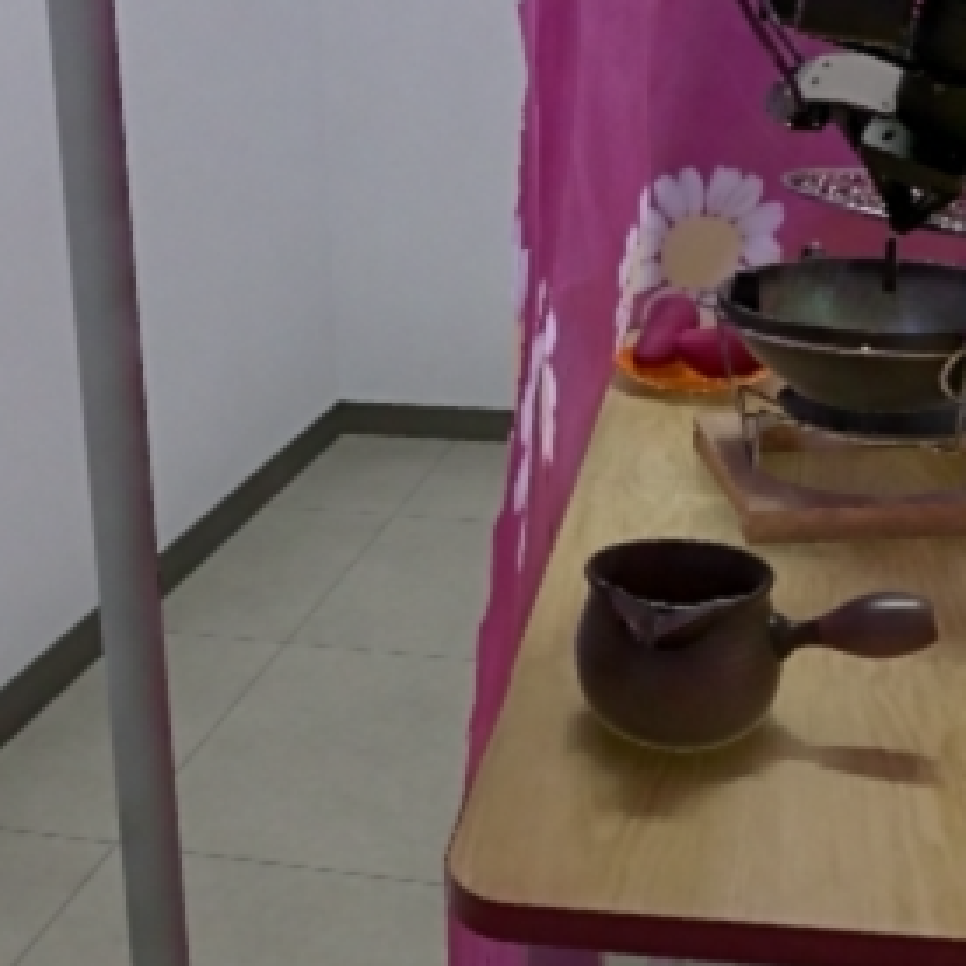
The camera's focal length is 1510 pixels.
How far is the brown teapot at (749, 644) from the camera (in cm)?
74.5
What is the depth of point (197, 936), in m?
1.802
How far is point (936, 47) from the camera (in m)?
0.882
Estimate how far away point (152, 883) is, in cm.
56.8
